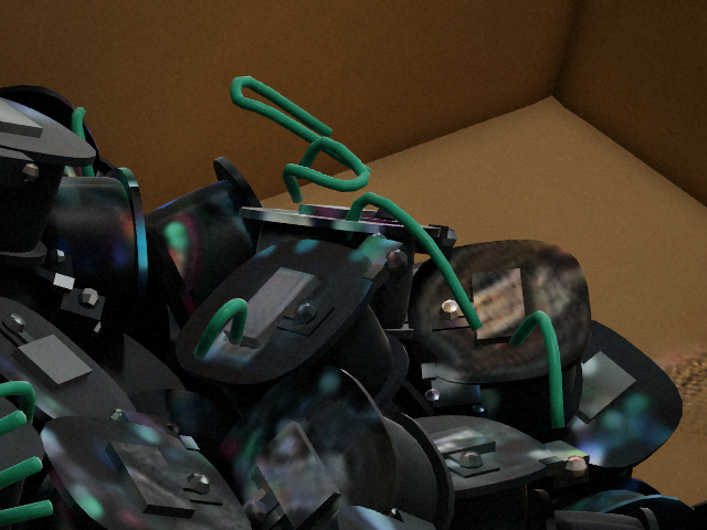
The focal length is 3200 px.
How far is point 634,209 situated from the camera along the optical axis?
803 millimetres

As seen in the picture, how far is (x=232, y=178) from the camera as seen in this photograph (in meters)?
0.627

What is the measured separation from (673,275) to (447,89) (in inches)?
2.92

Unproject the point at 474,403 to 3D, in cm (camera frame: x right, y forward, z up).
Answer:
(2.3, 59.5, -2.6)

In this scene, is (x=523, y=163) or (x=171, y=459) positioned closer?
(x=171, y=459)

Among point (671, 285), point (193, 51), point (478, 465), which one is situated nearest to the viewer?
point (478, 465)

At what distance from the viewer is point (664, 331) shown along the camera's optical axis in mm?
764

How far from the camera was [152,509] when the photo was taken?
0.510 meters

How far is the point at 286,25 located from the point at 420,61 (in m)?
0.054

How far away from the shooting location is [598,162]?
0.817 m

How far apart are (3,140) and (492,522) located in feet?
0.353

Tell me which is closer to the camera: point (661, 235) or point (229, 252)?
point (229, 252)

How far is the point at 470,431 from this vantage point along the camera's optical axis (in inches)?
22.21

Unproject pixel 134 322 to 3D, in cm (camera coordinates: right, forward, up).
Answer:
(-4.1, 59.9, -1.1)

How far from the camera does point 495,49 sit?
807 mm

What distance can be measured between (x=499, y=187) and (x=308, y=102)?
61 millimetres

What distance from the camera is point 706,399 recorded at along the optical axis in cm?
74.6

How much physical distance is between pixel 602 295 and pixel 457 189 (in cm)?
4.9

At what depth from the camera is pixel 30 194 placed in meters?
0.563

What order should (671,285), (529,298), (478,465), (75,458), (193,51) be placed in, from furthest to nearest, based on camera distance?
(671,285)
(193,51)
(529,298)
(478,465)
(75,458)

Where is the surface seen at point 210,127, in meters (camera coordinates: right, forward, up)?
(-0.033, 0.744, 0.032)

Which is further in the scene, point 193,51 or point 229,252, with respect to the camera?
point 193,51

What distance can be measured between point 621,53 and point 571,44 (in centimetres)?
1.6
